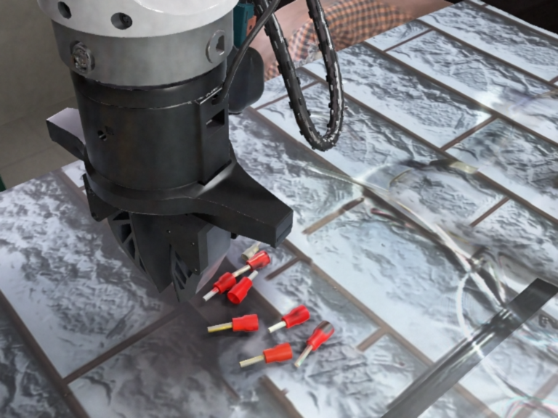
**Question:** Looking at this photo, what's the depth of the red ferrule at (241, 287)? A rough figure will do.
**Answer:** About 42 cm

**Question:** is point (433, 103) more distant from the lens than point (553, 369)
Reply YES or NO.
**Answer:** YES

**Question:** Looking at this photo, what's the depth of point (511, 121)? A rough figure will do.
**Answer:** About 59 cm

**Question:** i need the depth for point (537, 236)
A rough figure will do.
**Answer:** About 48 cm

